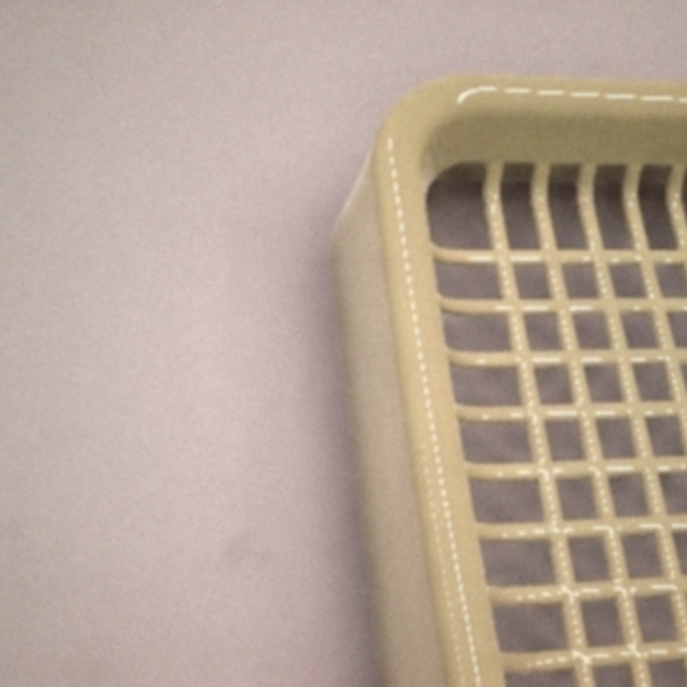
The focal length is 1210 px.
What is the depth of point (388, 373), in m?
0.183
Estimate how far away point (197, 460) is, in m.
0.198
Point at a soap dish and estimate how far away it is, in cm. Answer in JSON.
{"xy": [394, 403], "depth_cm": 18.0}
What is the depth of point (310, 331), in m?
0.213
